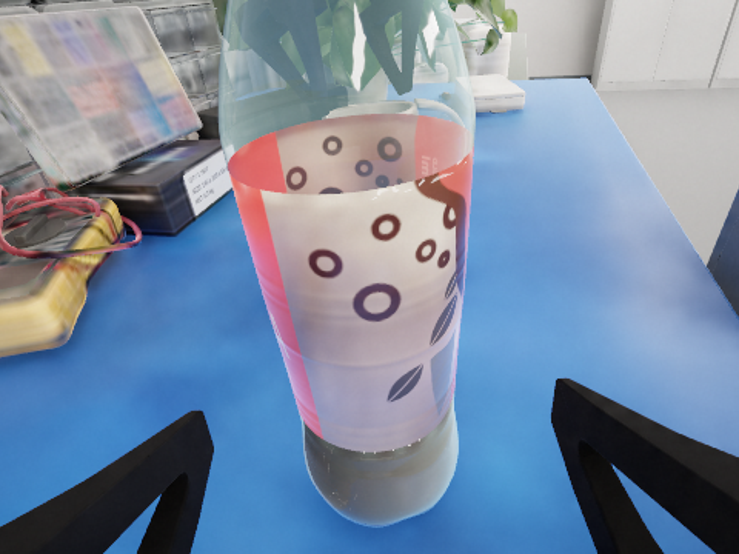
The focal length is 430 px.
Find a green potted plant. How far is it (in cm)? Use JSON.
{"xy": [498, 10], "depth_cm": 69.0}
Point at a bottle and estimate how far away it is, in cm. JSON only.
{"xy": [364, 208], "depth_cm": 9.1}
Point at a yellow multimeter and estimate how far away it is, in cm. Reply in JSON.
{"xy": [42, 311], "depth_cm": 26.4}
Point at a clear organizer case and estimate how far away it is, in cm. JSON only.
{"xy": [94, 113], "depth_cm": 39.8}
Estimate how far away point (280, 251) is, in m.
0.10
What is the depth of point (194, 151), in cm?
45.9
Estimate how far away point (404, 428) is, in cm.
13.6
